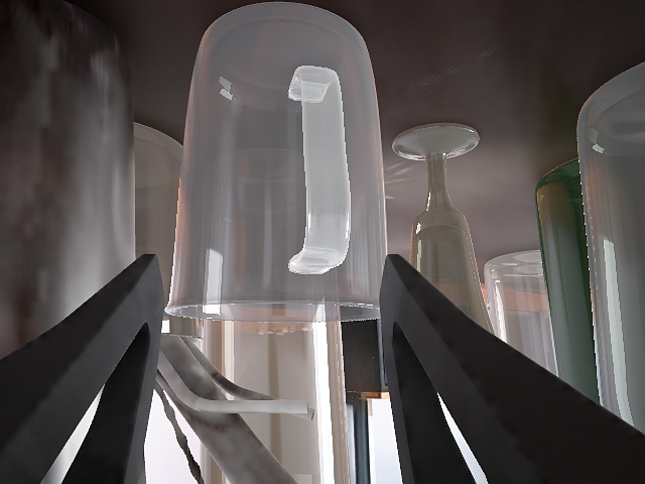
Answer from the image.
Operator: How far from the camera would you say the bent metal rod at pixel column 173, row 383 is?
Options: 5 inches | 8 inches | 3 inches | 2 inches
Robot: 8 inches
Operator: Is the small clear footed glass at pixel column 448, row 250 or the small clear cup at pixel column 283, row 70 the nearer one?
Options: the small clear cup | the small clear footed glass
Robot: the small clear cup
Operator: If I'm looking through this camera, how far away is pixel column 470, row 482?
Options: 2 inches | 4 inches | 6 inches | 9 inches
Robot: 4 inches
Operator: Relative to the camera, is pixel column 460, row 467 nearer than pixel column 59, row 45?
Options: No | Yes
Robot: Yes
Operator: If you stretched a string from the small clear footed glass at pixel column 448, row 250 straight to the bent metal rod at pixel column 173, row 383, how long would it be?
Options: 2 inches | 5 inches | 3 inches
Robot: 5 inches
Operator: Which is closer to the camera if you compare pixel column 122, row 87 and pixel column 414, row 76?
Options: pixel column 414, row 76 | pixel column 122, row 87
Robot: pixel column 122, row 87
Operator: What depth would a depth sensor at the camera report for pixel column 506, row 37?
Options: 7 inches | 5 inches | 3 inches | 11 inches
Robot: 7 inches
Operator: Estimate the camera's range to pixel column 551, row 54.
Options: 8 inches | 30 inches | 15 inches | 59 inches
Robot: 8 inches
